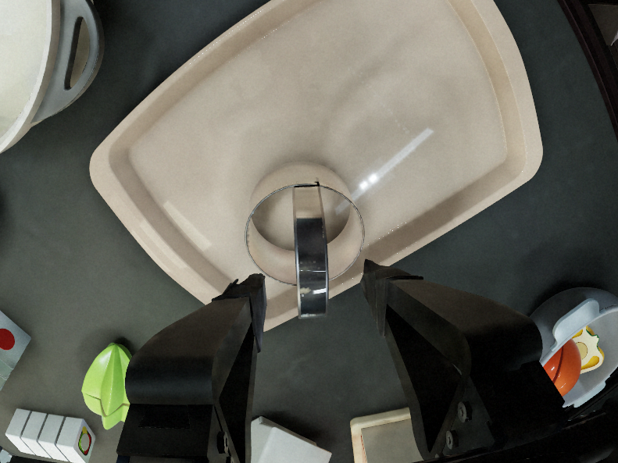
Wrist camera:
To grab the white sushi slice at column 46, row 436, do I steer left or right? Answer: left
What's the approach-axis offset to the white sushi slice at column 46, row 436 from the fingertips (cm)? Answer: 3.5 centimeters
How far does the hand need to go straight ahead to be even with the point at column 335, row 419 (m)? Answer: 0.065 meters
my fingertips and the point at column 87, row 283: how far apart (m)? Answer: 0.162 meters
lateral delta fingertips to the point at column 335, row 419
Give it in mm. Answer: right: 34 millimeters
